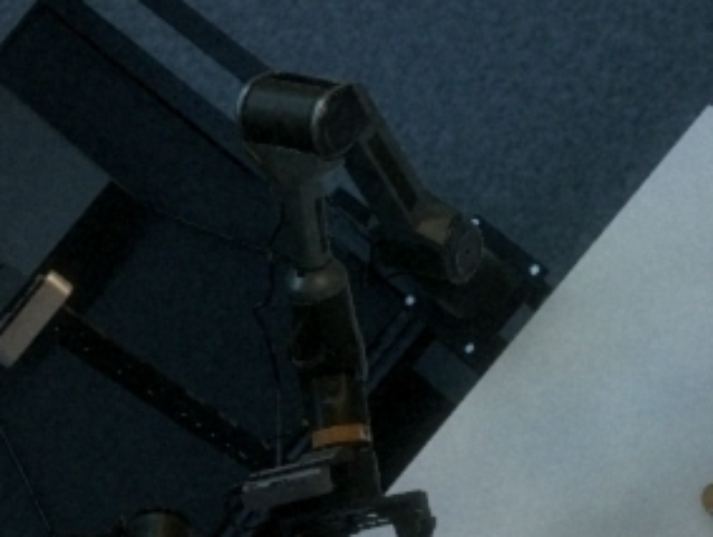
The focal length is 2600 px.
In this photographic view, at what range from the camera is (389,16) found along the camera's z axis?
3.85 meters

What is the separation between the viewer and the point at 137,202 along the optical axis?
295.6cm

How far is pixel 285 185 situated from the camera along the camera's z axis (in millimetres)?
2350

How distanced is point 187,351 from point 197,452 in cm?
12.2

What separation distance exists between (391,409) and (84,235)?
42.5 cm

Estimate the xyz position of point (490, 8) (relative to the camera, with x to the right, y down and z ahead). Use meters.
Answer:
(0.193, -0.375, 3.777)

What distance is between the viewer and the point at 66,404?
2.90 m

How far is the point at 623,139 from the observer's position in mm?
3591

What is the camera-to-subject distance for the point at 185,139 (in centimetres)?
297.3

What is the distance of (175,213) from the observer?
293.9 cm

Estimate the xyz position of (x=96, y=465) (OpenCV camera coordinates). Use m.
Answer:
(-0.283, 0.215, 2.853)

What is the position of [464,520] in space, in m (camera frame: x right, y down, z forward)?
(0.109, 0.253, 2.610)

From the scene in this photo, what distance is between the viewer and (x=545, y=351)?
2.65 m

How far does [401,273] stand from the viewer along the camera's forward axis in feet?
8.79
